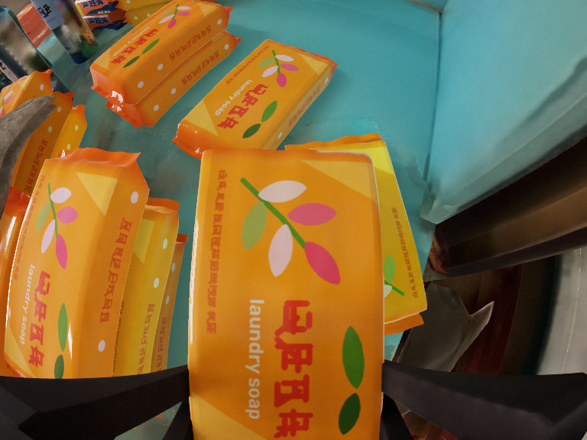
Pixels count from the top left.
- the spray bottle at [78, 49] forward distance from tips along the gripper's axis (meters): 0.13
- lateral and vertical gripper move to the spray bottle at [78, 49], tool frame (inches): 10 to the left, 11 up
